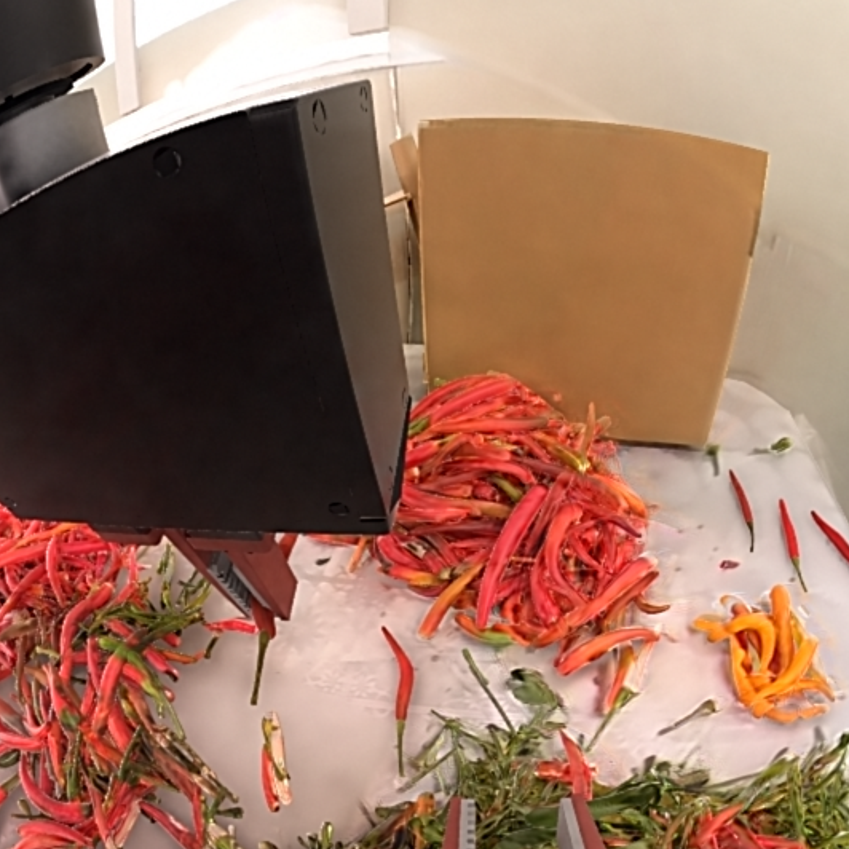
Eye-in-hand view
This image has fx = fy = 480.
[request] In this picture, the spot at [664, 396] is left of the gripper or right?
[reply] right
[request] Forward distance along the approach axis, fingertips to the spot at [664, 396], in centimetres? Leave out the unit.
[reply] 26.9
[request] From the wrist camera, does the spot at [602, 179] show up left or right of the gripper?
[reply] right
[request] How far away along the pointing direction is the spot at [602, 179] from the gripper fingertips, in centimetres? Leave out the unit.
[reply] 16.9
